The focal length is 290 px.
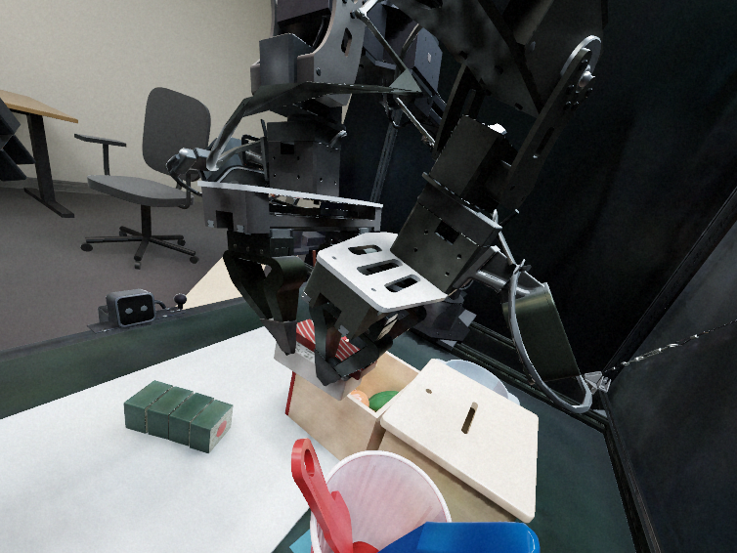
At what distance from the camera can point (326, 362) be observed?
201 millimetres

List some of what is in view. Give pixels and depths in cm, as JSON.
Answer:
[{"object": "blue utensil", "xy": [465, 545], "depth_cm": 15.2}, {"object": "red utensil", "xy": [337, 532], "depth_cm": 18.8}]

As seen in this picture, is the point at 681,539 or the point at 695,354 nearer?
the point at 681,539

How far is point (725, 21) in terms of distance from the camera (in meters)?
0.509

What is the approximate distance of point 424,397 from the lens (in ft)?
1.003

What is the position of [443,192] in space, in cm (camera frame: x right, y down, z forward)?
(4.4, -4.3, 16.2)

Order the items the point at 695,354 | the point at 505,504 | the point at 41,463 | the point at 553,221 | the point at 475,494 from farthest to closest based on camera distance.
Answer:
the point at 553,221 > the point at 695,354 > the point at 41,463 > the point at 475,494 > the point at 505,504

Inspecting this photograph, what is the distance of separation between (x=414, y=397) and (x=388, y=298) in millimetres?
217

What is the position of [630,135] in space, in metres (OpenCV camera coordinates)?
(0.569, -0.294, 0.595)

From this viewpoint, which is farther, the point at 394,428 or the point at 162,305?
the point at 162,305

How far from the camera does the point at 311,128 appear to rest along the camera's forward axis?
0.212 meters

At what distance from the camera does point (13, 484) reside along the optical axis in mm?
252

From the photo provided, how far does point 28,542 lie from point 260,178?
1.050 feet

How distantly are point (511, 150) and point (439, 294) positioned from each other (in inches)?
3.35

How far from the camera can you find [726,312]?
40.9cm

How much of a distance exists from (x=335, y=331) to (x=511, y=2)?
174 millimetres

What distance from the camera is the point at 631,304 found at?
0.611m

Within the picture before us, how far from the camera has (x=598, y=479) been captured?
37.8 cm
